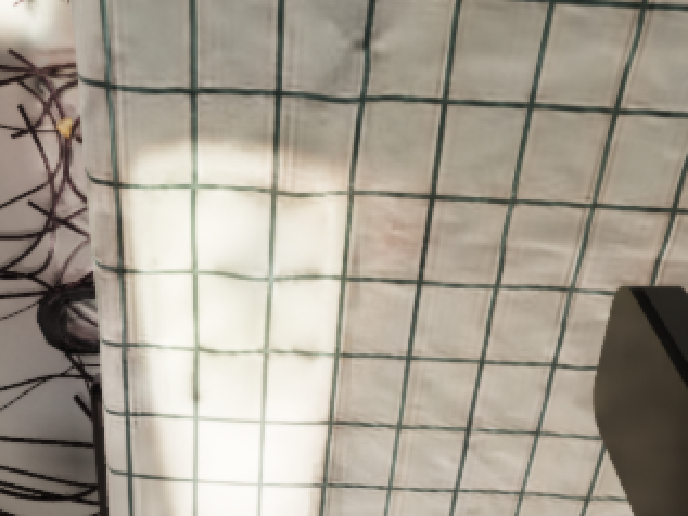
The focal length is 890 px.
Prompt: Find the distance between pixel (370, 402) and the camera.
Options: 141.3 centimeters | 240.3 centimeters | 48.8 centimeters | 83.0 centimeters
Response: 48.8 centimeters

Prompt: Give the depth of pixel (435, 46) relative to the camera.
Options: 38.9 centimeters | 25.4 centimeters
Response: 38.9 centimeters

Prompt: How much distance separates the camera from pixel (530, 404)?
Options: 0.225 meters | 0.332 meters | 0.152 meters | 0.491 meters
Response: 0.491 meters

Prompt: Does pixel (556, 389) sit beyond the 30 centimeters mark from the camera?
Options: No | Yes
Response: Yes

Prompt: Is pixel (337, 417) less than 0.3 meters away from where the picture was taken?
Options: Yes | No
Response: No

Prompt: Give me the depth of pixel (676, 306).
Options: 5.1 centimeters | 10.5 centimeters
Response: 10.5 centimeters

